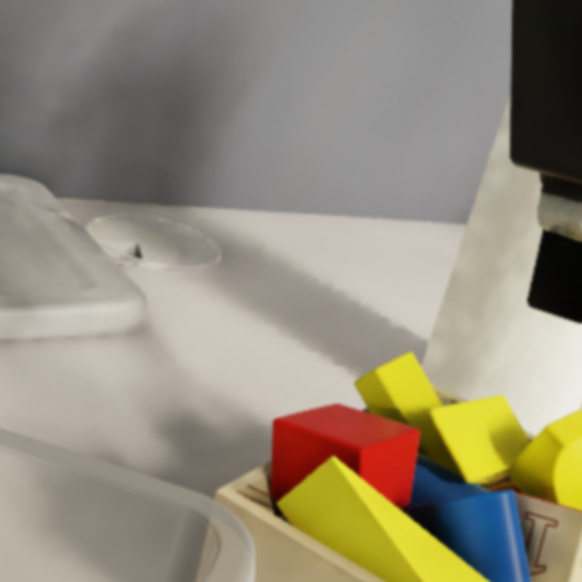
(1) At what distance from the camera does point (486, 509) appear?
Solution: Approximately 251 mm.
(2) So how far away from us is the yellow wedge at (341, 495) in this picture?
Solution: Maybe 237 mm.
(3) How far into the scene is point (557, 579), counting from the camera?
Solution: That's 252 mm.
